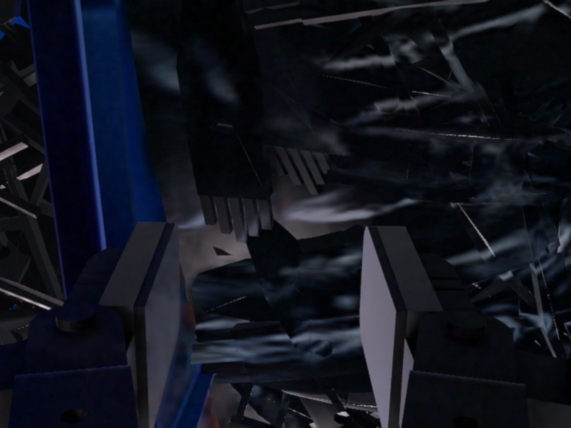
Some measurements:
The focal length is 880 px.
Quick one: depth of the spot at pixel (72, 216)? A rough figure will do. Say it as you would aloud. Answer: Twenty centimetres
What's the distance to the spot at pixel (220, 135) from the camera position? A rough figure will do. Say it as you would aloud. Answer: Twenty-five centimetres
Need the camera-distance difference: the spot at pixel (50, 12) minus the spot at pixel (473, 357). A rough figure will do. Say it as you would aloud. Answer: Eight centimetres
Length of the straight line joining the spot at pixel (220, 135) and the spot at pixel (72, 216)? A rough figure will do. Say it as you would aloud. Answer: Six centimetres
